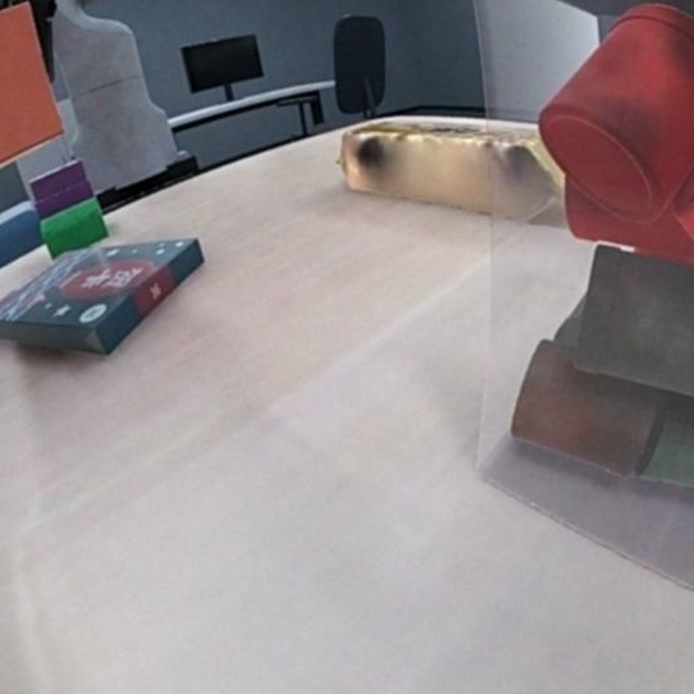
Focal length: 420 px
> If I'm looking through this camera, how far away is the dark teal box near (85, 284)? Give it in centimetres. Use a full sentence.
In camera coordinates, the dark teal box near (85, 284) has a depth of 21.7 cm.
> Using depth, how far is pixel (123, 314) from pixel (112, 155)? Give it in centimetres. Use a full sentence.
The actual distance between pixel (123, 314) and pixel (112, 155) is close to 39.9 cm.
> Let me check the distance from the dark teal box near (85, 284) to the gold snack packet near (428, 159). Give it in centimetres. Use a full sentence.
A straight line from the dark teal box near (85, 284) to the gold snack packet near (428, 159) would be 23.4 cm long.
